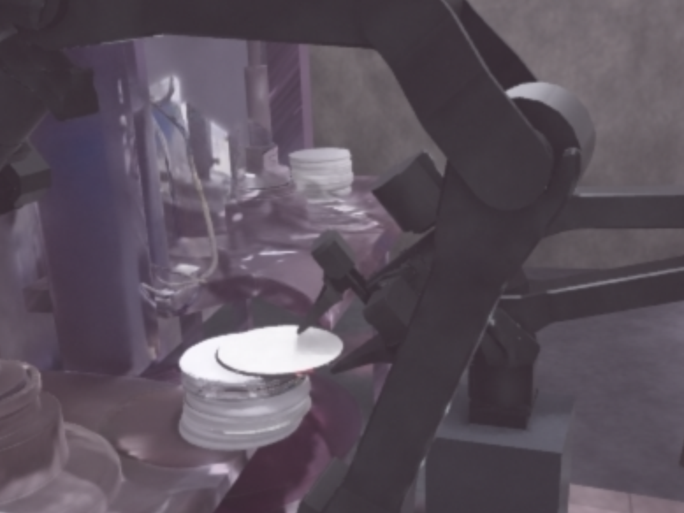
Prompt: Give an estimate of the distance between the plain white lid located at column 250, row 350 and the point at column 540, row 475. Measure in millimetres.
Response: 331

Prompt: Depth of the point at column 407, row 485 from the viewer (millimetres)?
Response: 468

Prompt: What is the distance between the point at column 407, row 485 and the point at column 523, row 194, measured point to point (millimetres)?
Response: 178

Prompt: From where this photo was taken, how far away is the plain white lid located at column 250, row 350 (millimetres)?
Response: 941

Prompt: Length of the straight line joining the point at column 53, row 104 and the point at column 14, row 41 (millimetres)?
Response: 39

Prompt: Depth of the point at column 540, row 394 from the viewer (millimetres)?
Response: 1008

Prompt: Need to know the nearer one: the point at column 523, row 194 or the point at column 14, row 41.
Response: point at column 523, row 194

